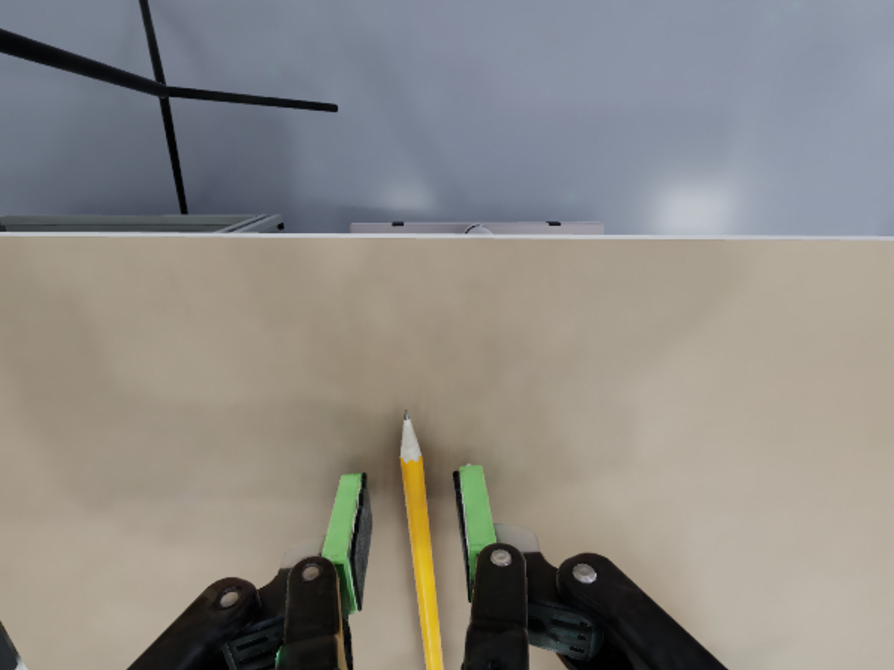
Question: To get the tool pointing straight at the spot at [347, 447], which way do I go and by how much? Answer in a sentence.
Answer: In the wrist camera view, aligning the jaws with the spot at [347, 447] takes a move of 1 inch to the left and 0 inches up.

Question: How far must I translate sideways so my jaws align with the spot at [724, 432]? Answer in a sentence.
Answer: To be in line with the spot at [724, 432], the fingertips should slide 4 inches to the right.

Question: Is the separation between the spot at [541, 527] and the tool tip below 3 inches?
Answer: Yes.

